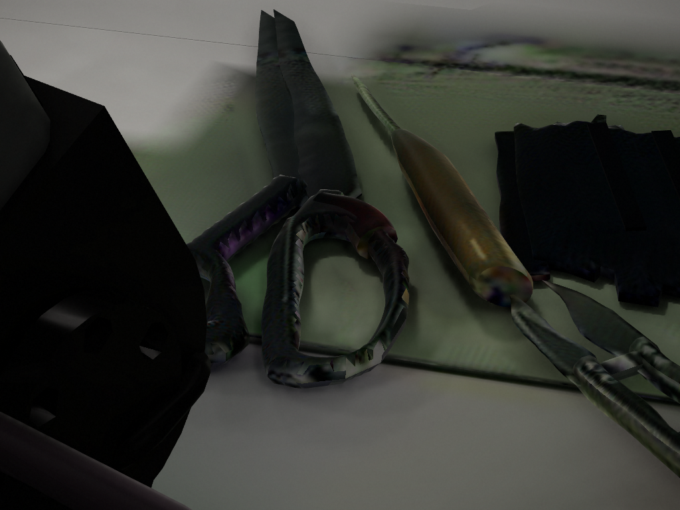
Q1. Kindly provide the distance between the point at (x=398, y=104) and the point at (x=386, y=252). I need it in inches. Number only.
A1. 4.5

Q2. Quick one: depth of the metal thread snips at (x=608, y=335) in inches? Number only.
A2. 21.2

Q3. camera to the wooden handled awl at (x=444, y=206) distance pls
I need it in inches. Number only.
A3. 22.9

